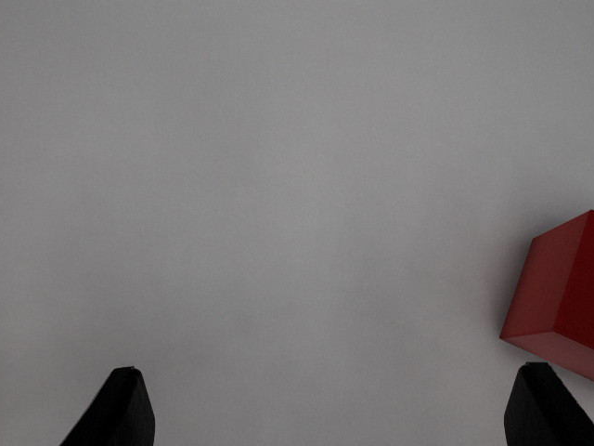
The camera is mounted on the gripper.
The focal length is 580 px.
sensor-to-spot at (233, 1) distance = 26.8 centimetres
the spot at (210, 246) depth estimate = 23.9 centimetres
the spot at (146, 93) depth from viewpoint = 25.4 centimetres
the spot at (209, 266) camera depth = 23.7 centimetres
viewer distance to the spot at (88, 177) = 24.3 centimetres
